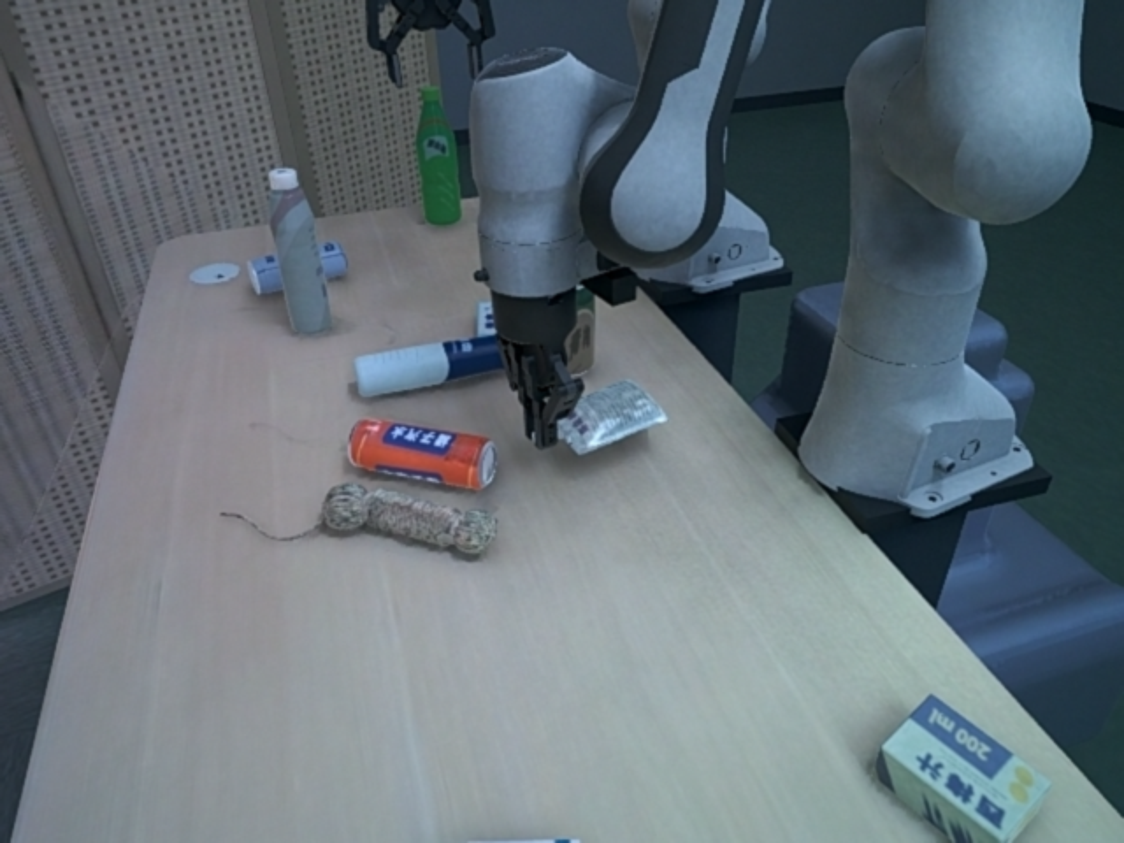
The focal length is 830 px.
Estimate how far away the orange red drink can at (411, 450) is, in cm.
83.6
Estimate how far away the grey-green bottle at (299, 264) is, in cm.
106.7
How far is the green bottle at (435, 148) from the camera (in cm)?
131.9
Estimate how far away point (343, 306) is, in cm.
118.5
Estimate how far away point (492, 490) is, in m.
0.831
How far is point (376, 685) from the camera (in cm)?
63.9
